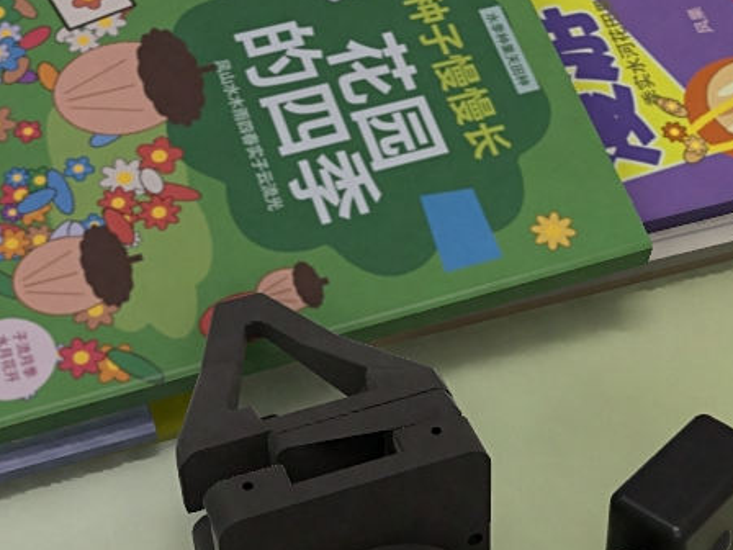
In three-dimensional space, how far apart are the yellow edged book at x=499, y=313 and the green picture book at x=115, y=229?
121 mm
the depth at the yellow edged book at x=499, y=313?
511 mm
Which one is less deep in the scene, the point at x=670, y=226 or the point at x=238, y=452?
the point at x=238, y=452
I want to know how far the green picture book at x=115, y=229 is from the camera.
484 mm
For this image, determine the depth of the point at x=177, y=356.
461 mm
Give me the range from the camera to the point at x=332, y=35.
526 mm
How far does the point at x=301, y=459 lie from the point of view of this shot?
381 mm
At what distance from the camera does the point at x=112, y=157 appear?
498 mm
